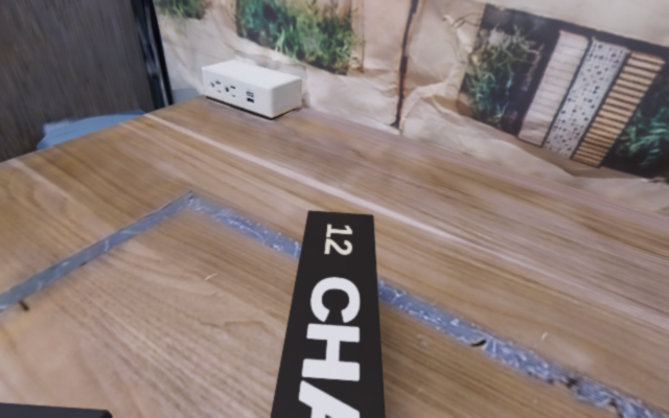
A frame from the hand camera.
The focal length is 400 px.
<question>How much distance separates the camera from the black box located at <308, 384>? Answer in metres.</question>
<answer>0.160</answer>
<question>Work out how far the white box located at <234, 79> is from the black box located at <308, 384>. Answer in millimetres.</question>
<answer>505</answer>
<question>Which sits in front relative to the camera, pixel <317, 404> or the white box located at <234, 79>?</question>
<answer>pixel <317, 404></answer>
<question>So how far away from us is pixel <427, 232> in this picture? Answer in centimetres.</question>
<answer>37.9</answer>
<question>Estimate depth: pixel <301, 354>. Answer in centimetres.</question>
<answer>17.1</answer>
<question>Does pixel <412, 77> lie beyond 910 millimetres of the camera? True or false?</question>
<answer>False.</answer>
